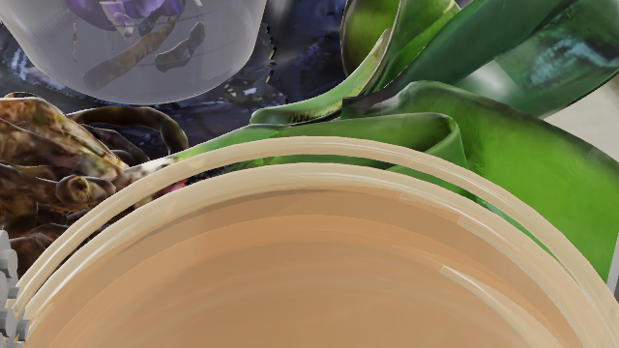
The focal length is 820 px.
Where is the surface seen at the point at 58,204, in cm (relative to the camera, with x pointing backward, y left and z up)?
(-26.5, 8.1, -1.0)

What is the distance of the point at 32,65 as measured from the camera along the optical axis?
40.9 cm

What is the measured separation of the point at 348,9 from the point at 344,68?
27 mm

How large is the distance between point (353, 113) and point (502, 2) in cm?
7.7

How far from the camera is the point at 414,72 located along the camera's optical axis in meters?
0.291

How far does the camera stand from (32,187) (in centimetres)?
25.7

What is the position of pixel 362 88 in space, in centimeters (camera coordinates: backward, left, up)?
(-30.8, -2.0, 3.2)

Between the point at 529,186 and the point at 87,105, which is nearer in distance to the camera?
the point at 529,186

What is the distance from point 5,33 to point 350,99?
0.756ft

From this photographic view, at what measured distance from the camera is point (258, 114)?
289 millimetres

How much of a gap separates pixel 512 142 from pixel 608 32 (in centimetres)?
13.2

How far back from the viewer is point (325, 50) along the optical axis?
0.411 m

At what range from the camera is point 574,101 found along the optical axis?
0.328 m

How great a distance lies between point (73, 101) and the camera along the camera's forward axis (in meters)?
0.387

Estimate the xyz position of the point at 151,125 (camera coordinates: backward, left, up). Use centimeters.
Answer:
(-34.2, 6.6, 2.0)

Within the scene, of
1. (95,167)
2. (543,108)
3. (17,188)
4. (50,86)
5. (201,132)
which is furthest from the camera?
(50,86)

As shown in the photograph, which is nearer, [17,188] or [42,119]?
[17,188]

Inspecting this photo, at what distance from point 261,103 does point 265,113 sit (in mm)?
102

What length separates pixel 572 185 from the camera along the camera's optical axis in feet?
0.755

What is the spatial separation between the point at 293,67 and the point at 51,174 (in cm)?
16.1

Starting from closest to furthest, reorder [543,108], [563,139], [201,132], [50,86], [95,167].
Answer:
[563,139], [95,167], [543,108], [201,132], [50,86]

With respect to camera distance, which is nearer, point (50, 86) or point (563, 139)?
point (563, 139)

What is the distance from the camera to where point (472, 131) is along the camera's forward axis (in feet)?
0.835
